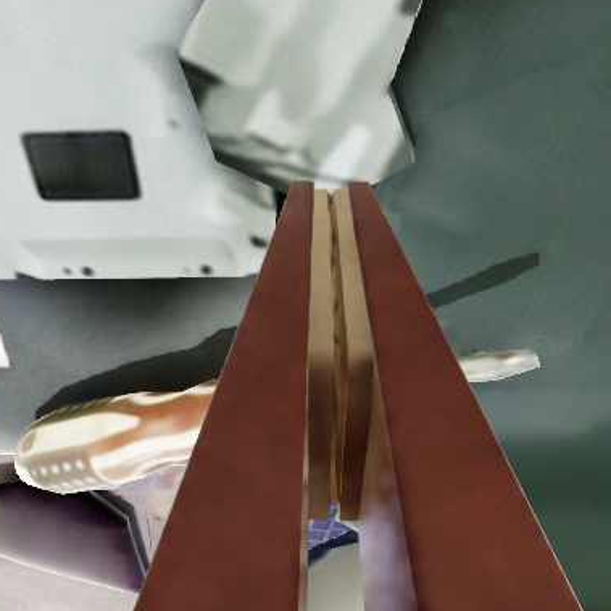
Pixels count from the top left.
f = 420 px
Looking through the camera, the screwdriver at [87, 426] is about 0.165 meters away.
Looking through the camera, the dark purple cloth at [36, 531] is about 0.485 meters away.
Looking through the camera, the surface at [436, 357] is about 0.031 meters away.
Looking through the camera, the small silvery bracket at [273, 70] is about 0.096 meters away.
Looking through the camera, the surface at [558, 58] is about 0.101 meters away.
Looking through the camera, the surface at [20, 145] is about 0.113 meters away.
